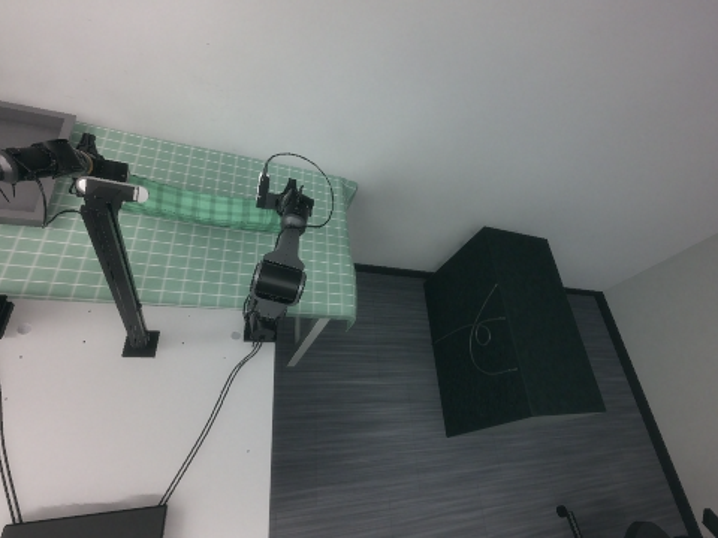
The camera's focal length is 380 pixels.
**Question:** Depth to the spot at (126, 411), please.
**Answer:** 0.97 m

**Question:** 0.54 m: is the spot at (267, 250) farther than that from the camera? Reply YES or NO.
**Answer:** YES

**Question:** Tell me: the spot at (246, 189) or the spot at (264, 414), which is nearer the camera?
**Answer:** The spot at (264, 414)

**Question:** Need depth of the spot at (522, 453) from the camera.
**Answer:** 2.06 m

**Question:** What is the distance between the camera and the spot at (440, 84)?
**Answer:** 1.21 m

